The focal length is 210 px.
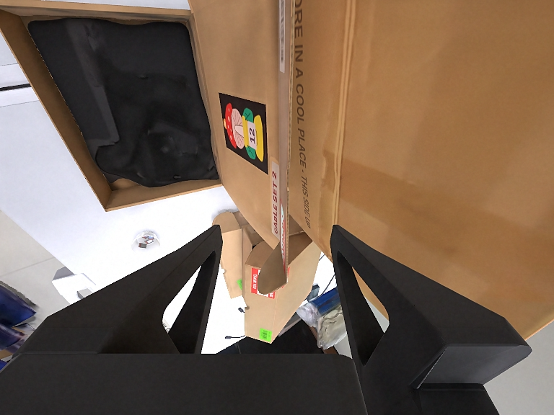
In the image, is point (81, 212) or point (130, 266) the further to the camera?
point (130, 266)

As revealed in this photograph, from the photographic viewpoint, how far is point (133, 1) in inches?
11.93

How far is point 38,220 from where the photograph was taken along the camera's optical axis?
0.386 m

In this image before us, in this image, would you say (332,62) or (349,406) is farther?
(332,62)

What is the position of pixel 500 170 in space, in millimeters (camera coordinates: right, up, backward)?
(114, 19, -109)

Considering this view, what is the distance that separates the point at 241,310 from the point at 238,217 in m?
0.443

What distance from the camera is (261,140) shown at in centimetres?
24.4

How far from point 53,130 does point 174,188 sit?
19.2 centimetres

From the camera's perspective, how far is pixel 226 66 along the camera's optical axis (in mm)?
255

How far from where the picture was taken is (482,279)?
0.444ft

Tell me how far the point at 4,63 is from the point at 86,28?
12.2 centimetres

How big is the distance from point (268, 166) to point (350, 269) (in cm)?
17.1

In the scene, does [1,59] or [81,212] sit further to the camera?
[81,212]

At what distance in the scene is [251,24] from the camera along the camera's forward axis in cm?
19.1

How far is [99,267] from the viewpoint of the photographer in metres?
0.481

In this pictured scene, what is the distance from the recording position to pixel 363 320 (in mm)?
94

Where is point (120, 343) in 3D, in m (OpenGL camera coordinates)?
(-0.035, -0.031, -0.048)

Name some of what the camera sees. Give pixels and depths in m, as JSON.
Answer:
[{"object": "small cup", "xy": [151, 248], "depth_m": 0.497}]
